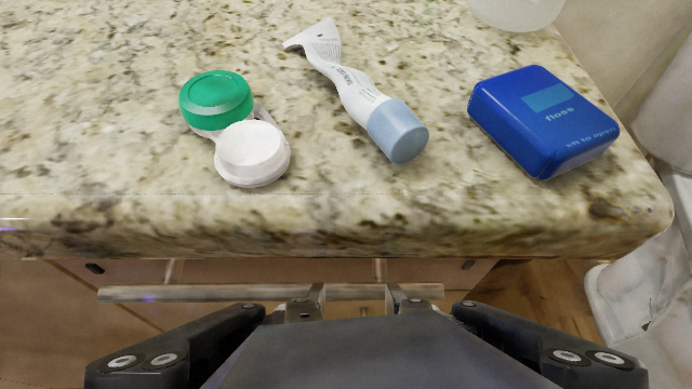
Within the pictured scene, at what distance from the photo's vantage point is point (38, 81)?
0.589ft

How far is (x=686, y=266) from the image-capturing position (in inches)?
28.30

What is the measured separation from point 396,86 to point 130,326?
361 millimetres

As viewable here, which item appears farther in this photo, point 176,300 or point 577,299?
point 577,299

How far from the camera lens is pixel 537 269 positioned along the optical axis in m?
1.02

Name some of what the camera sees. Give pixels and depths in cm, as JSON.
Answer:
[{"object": "green round cap", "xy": [203, 107], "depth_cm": 14.8}, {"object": "white tube", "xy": [321, 34], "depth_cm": 20.0}]

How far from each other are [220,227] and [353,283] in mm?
94

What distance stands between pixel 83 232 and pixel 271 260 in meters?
0.11

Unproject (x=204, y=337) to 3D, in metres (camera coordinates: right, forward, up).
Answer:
(-0.042, 0.103, -0.043)

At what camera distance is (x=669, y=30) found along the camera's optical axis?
67.5 cm

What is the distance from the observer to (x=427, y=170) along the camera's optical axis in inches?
5.97

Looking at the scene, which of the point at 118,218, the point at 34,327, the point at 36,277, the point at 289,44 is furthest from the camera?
the point at 34,327

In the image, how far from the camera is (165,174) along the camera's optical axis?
14.6cm

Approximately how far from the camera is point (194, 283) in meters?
0.20

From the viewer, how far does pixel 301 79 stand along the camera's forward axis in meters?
0.19

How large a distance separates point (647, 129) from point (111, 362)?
3.164ft

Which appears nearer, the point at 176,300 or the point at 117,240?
the point at 117,240

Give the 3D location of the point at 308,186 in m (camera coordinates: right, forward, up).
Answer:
(-0.016, 0.145, 0.003)
